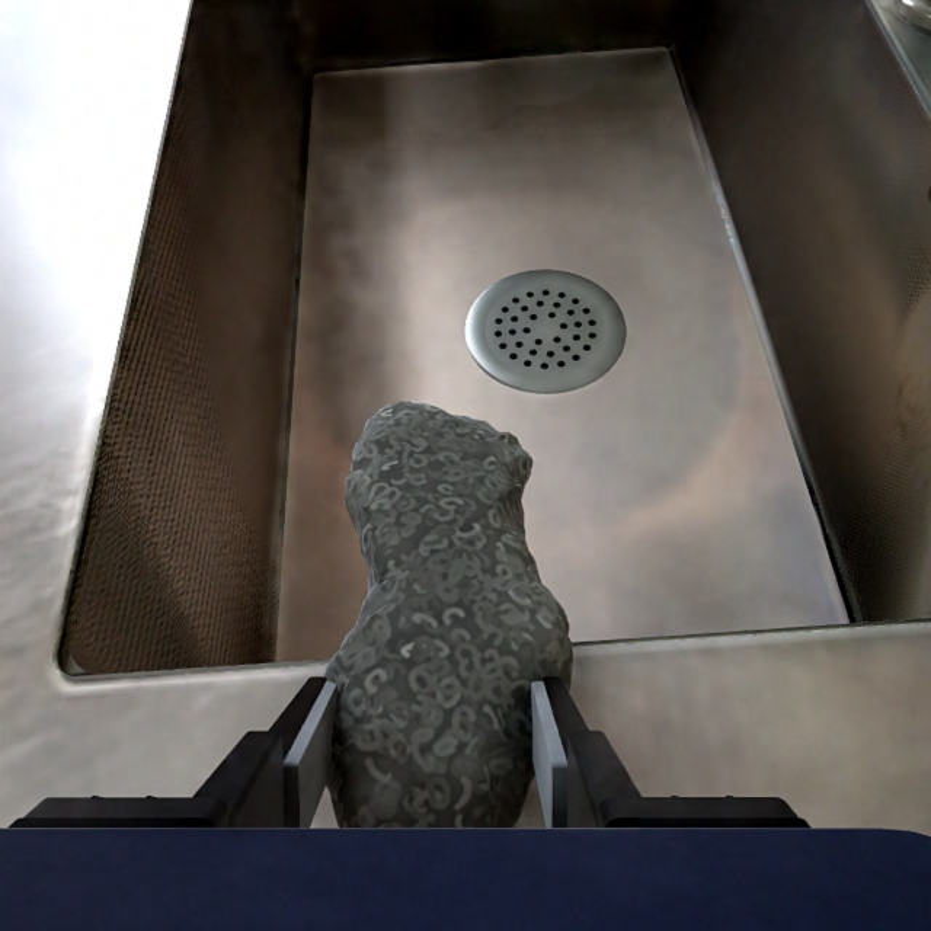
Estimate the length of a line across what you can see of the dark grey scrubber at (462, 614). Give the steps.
True span: about 5.4 cm
Endpoints: (359, 614), (565, 614)
Span in pixels = 565 - 359 = 206 px
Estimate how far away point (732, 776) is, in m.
0.225
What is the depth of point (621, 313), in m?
0.573
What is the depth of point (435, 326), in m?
0.576
